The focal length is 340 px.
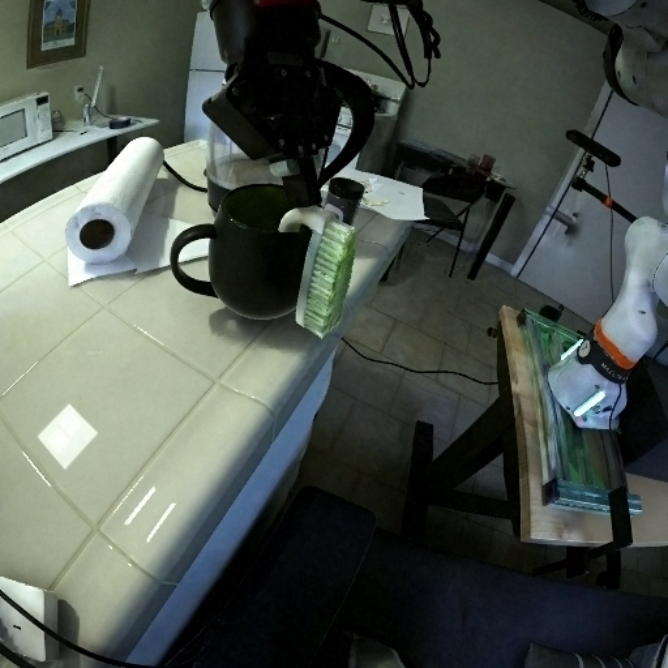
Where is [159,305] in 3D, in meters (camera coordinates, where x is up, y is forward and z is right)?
(0.028, 0.307, -0.175)

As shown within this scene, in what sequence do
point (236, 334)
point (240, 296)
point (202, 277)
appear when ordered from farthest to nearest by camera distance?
1. point (202, 277)
2. point (236, 334)
3. point (240, 296)

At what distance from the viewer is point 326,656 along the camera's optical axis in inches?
14.42

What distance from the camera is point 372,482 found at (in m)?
1.17

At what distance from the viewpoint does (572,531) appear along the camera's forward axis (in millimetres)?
408

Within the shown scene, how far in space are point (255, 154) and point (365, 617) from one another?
2.543 ft

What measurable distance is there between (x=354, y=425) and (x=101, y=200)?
1211 mm

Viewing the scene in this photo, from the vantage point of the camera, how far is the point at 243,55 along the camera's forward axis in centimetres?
15.6

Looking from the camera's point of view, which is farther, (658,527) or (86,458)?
(658,527)

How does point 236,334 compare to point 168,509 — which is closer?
point 168,509

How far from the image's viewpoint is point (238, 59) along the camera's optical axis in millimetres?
159

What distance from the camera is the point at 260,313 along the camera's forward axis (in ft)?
0.95

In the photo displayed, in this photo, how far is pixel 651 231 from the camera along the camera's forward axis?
14.61 inches

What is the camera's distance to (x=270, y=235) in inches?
9.23

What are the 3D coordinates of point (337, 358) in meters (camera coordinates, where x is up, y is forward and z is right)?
(-0.112, 1.558, 0.015)

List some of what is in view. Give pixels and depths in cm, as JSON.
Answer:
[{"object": "white paper towel roll", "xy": [94, 225], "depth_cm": 32.9}]

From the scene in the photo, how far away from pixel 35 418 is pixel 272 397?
0.21 meters

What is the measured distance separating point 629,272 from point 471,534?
109.6 cm
